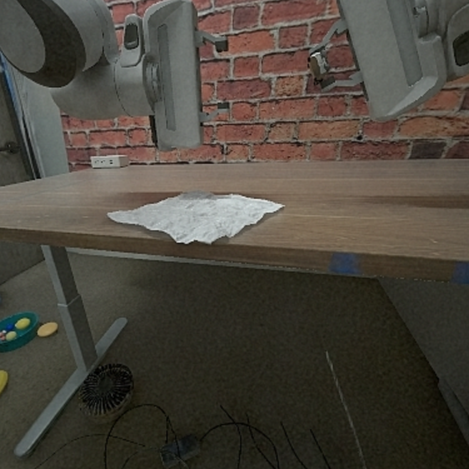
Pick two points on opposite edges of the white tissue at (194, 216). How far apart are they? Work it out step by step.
Physical size ≈ 21.6 cm
Endpoints: (107, 212), (257, 220)
Size in pixels = √((257 - 107)² + (220 - 212)²) = 150 px
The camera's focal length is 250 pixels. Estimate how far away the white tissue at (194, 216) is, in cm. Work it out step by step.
Depth = focal length · physical size / size in pixels = 250 · 21.6 / 150 = 36.0 cm
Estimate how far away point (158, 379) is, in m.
1.081
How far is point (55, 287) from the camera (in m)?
0.953
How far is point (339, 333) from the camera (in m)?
1.269
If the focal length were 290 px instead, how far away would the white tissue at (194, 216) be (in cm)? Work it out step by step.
Depth = focal length · physical size / size in pixels = 290 · 21.6 / 150 = 41.8 cm
